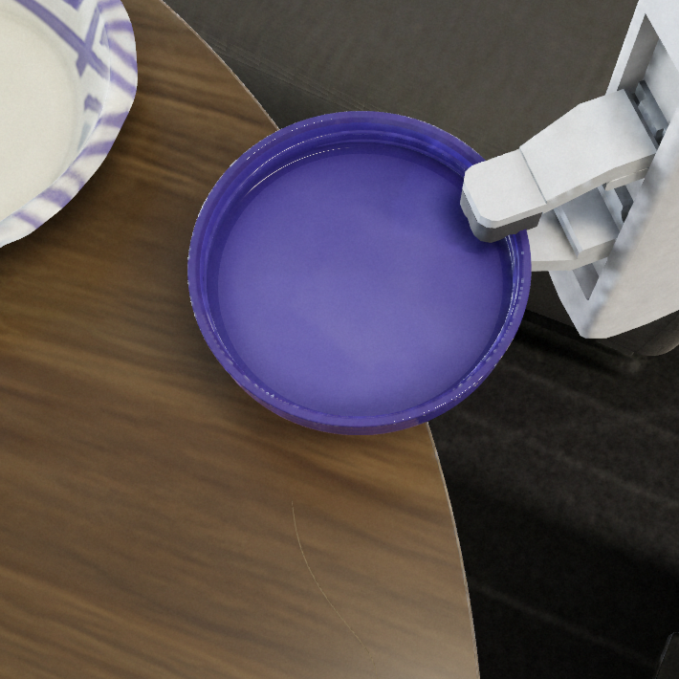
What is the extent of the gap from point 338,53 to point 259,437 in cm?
85.7

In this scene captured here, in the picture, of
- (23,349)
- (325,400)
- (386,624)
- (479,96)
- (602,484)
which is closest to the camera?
(325,400)

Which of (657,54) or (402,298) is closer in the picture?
(657,54)

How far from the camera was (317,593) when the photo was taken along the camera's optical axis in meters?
0.376

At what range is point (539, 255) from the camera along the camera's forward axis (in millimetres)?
366

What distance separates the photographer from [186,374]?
0.402m

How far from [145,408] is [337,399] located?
0.087 m

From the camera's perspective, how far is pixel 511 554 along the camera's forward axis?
145.1 centimetres

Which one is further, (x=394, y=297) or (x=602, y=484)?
(x=602, y=484)

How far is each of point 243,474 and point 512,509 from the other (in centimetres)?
111.8

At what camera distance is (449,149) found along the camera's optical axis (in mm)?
351

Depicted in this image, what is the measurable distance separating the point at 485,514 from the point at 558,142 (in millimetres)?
1177

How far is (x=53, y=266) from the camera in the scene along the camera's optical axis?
0.416 m

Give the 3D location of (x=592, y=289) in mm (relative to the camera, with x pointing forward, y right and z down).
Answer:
(414, 86, -17)

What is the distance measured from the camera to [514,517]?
4.809ft

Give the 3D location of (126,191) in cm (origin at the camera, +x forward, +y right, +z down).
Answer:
(42.5, -7.4, -5.2)

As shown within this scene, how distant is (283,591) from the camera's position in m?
0.377
